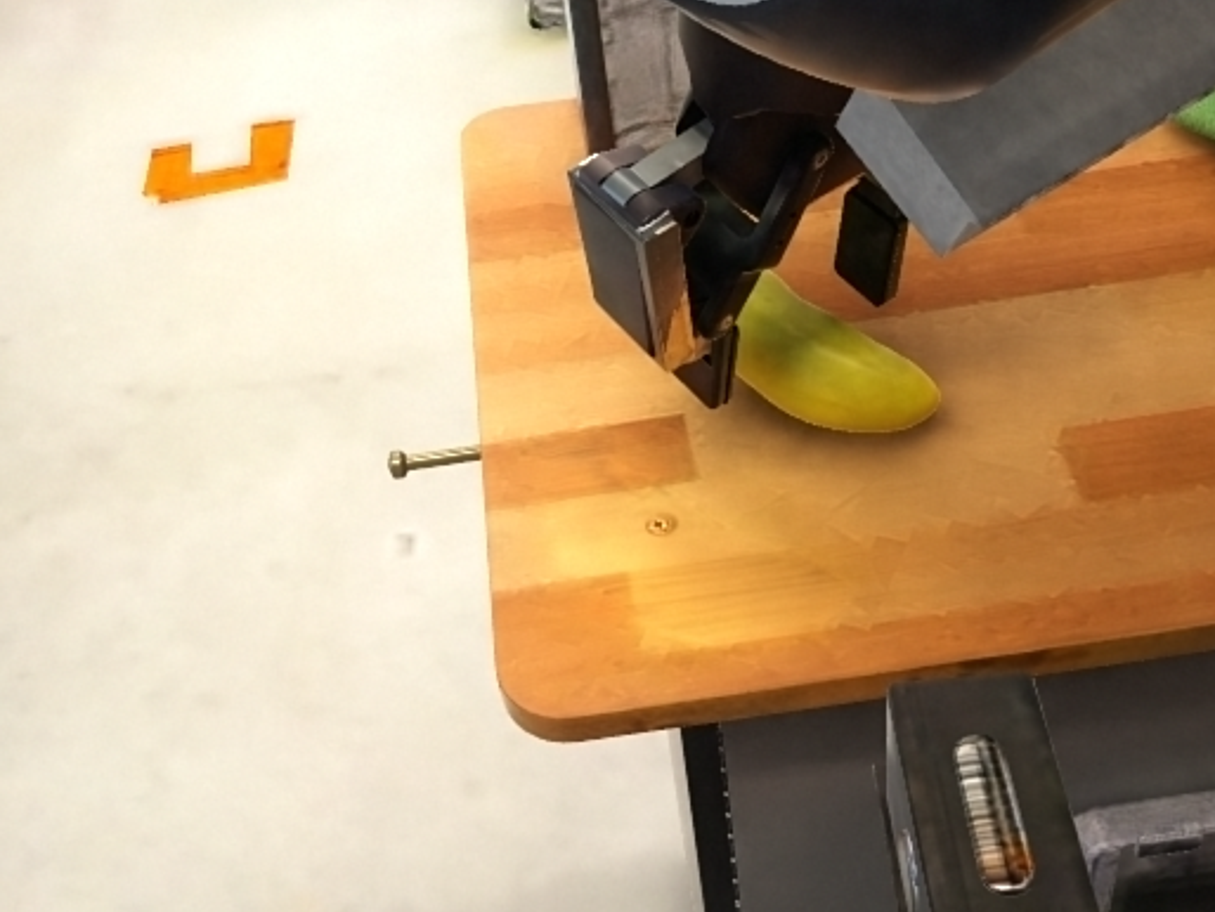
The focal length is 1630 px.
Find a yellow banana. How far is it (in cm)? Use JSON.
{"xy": [863, 388], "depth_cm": 48.3}
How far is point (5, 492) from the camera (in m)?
1.364
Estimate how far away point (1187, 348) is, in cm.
51.0
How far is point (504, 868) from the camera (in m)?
1.039
